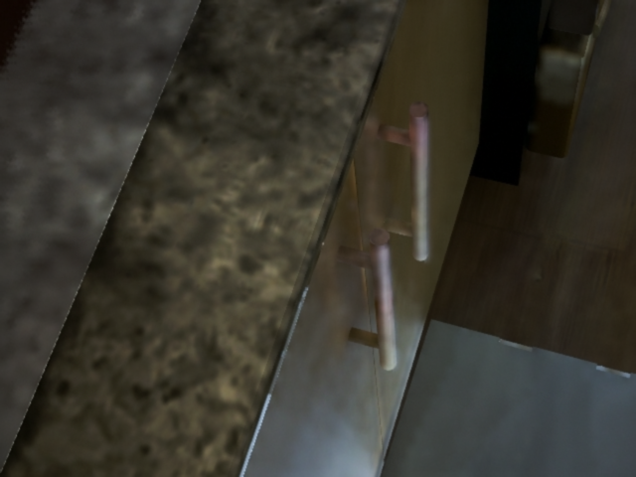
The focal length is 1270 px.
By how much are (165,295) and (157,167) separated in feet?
0.22

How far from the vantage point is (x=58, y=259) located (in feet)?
1.74

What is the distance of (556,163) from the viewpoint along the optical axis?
155.2 cm

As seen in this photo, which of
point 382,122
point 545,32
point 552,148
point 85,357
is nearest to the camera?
point 85,357

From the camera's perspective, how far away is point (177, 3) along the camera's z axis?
1.953ft

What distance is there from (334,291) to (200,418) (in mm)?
264

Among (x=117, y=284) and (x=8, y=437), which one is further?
(x=117, y=284)

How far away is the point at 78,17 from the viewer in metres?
0.49

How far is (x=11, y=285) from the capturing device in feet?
1.61

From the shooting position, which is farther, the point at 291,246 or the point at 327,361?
the point at 327,361

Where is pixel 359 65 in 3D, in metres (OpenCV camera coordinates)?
(0.020, -0.085, 0.621)

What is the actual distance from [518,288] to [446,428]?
10.82 inches

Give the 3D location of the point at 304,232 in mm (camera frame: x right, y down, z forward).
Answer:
(-6, -3, 581)

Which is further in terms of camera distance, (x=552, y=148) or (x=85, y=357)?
(x=552, y=148)

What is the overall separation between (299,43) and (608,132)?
39.67 inches

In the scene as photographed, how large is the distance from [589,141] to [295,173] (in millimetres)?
1031

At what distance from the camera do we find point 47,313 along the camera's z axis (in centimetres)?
53.1

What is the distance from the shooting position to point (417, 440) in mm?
1259

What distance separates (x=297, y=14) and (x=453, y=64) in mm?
469

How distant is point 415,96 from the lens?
93.1 centimetres

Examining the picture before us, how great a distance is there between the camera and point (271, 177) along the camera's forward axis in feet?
1.95

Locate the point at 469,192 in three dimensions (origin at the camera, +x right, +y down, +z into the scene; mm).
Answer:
(184, -56, 1543)

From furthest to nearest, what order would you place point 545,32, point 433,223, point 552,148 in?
point 552,148 > point 545,32 > point 433,223
